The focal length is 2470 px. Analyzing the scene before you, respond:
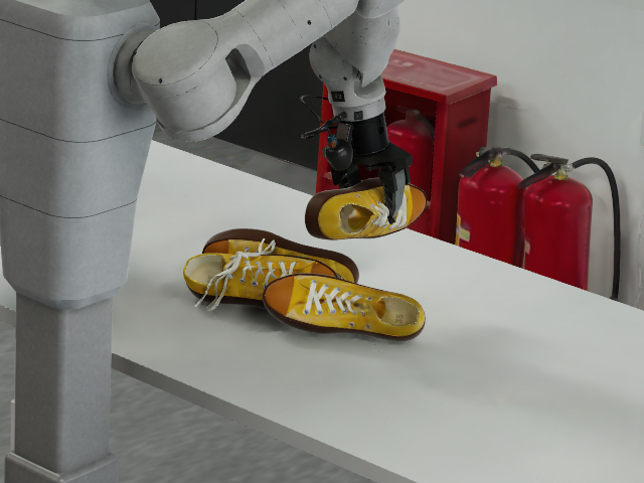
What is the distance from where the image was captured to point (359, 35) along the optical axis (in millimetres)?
3338

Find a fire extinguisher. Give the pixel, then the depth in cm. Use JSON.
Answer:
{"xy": [557, 240], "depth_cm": 526.9}

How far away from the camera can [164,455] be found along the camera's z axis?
4899 mm

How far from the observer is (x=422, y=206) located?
3652mm

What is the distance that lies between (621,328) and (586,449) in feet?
1.408

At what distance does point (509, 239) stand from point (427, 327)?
1.726 m

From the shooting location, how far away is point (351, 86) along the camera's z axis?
3.474 metres

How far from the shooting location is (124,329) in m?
3.567

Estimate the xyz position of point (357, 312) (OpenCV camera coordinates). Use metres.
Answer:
(0.051, 0.101, 3.537)

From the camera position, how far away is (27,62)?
10.420 feet

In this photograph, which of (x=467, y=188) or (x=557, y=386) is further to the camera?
(x=467, y=188)

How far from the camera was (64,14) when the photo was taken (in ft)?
10.262

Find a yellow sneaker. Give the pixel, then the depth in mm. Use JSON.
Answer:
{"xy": [399, 319], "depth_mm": 3571}

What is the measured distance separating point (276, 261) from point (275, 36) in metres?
0.596

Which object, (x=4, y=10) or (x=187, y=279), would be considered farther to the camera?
(x=187, y=279)

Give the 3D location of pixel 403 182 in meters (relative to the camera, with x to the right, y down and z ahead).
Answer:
(0.116, -0.084, 3.551)

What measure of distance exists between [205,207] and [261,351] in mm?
586

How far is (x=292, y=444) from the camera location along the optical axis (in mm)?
3291

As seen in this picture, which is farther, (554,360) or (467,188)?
(467,188)
